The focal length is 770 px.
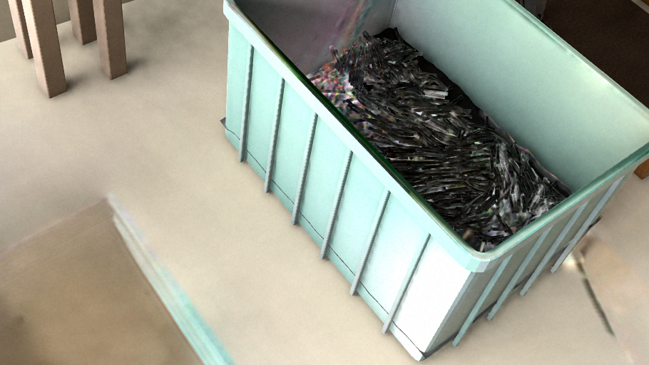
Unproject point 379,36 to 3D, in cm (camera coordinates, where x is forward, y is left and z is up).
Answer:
(159.6, -11.3, 30.3)

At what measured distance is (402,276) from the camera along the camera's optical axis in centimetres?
116.4

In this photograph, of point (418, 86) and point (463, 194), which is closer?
point (463, 194)

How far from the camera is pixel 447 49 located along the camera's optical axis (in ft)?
4.923

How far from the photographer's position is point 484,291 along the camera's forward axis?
3.749 ft

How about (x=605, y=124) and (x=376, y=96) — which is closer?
(x=605, y=124)

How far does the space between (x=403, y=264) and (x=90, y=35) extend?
0.863m

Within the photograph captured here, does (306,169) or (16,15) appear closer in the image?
(306,169)

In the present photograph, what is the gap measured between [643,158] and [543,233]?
0.198 meters

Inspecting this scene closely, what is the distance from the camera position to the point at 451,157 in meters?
1.433

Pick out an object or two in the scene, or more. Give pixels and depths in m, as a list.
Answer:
- wooden stool (33, 3): 1.311 m
- pale turquoise crate (268, 79): 1.240 m

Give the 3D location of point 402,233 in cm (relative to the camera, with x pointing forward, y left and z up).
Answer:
(110.9, -11.3, -7.4)

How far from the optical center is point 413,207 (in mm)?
1038

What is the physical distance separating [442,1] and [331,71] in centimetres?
25.7

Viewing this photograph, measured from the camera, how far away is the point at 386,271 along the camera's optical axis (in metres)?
1.197

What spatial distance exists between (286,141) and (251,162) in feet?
0.582

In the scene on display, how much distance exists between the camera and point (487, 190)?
132.6 cm

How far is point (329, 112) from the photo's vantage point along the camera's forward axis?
3.640ft
